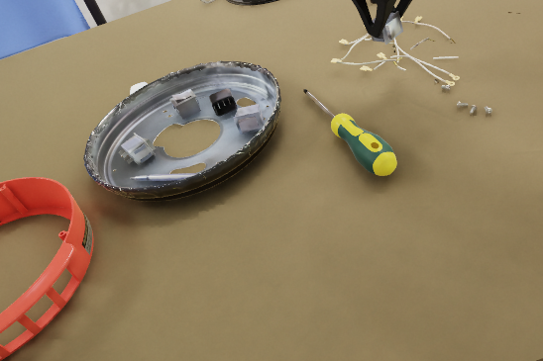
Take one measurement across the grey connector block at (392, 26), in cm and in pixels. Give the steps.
Physical size ≈ 3.3 cm
Edge pixels: (380, 41), (400, 18)
Size in pixels = √((400 - 380)² + (41 - 18)²) = 30 px
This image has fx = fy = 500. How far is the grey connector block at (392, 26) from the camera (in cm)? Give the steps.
Depth = focal length · physical size / size in pixels = 500 · 3.3 / 30 = 55.0 cm
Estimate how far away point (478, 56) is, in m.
0.591
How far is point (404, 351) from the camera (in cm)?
35.5
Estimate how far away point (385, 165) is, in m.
0.464
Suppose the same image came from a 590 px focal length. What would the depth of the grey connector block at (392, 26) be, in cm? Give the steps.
Depth = focal length · physical size / size in pixels = 590 · 3.3 / 30 = 64.9 cm
